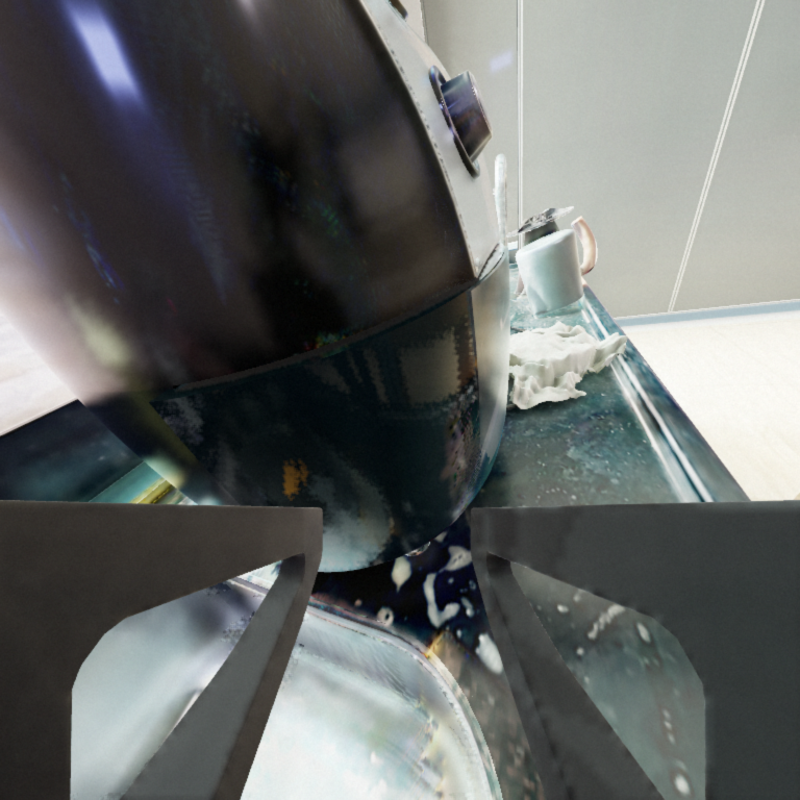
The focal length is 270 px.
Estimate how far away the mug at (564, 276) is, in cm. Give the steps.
Physical size ≈ 11.8 cm
Edges: (543, 237), (577, 300)
Apparent size = √((577 − 543)² + (300 − 237)²) = 72 px
Depth = focal length × physical size ÷ apparent size = 270 × 11.8 ÷ 72 = 44.2 cm
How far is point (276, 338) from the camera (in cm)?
8.2
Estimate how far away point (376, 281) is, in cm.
8.6
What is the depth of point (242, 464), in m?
0.097
